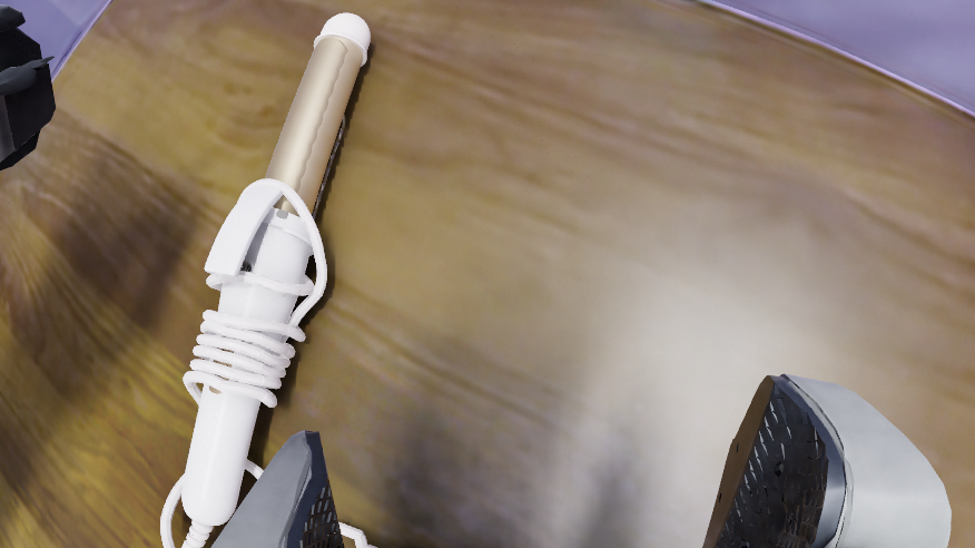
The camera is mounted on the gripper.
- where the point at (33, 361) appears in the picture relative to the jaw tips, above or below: Above.
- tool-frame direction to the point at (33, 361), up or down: Down.
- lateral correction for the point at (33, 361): Left.
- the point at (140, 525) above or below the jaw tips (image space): Below.
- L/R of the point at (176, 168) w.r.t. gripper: Left.
